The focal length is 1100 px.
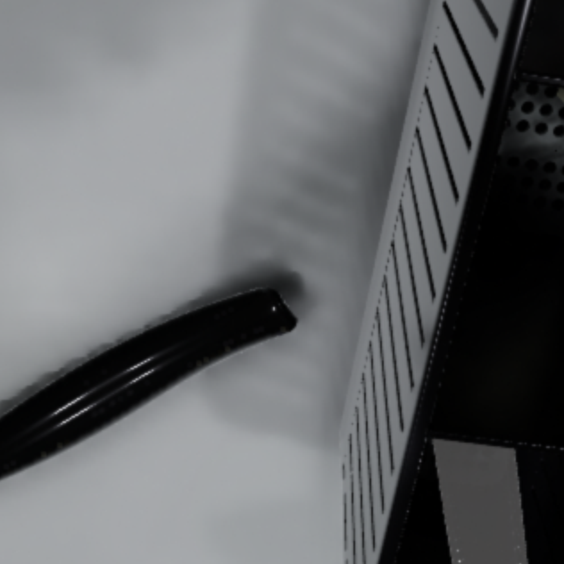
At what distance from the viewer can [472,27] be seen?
0.215 m

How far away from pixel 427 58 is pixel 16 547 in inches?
8.35

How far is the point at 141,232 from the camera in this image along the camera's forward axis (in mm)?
313

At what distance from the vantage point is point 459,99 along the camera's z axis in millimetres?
218

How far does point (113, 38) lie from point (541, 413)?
148 mm

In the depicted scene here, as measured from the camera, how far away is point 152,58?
289 millimetres

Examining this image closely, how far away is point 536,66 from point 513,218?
12.3 centimetres

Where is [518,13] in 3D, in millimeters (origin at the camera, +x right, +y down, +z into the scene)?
(37, -42, 172)

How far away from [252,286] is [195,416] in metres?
0.049

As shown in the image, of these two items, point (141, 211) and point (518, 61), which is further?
point (141, 211)

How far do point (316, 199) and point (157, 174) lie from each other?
4.5 cm

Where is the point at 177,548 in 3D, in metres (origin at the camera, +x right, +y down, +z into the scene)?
(-0.035, 0.088, 0.368)

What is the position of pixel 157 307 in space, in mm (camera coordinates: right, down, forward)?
(-36, 8, 325)

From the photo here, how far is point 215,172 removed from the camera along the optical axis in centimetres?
30.5

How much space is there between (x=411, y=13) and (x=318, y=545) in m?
0.179

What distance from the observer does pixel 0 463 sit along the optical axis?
0.336m

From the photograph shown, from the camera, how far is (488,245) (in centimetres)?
28.7

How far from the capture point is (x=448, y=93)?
0.232m

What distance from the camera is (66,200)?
308mm
